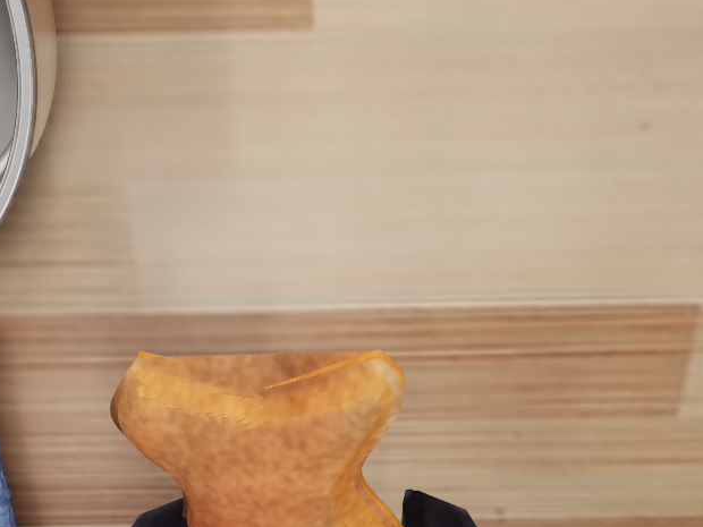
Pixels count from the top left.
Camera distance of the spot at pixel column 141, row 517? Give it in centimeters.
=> The depth is 13.4 centimeters.
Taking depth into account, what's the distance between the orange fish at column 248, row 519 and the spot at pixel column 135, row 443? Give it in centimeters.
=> Roughly 2.1 centimeters in a straight line.
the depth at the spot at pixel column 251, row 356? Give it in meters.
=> Maybe 0.110 meters.
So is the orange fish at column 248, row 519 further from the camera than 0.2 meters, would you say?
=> no
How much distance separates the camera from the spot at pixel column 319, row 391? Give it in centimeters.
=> I'd estimate 10.9 centimeters.
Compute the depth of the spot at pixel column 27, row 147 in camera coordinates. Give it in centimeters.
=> 12.4 centimeters.
